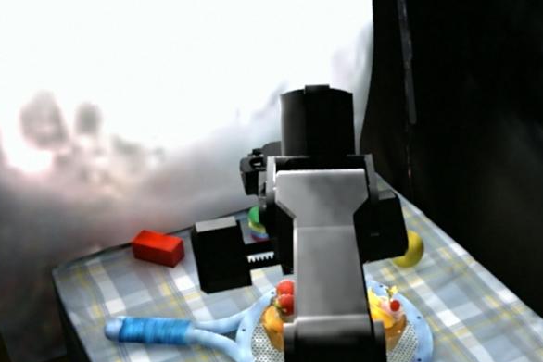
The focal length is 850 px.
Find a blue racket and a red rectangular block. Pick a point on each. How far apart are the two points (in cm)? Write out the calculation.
Blue racket: pixel (124, 326), depth ≈ 99.1 cm
Red rectangular block: pixel (171, 255), depth ≈ 110.0 cm
Offset across the image ≈ 8.9 cm
Depth offset = 110.0 - 99.1 = 10.9 cm
Straight-line distance = sqrt(offset across the image^2 + depth offset^2) = sqrt(8.9^2 + 10.9^2) = 14.1 cm
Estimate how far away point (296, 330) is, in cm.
40.6
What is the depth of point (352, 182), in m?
0.562
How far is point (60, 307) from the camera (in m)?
1.094
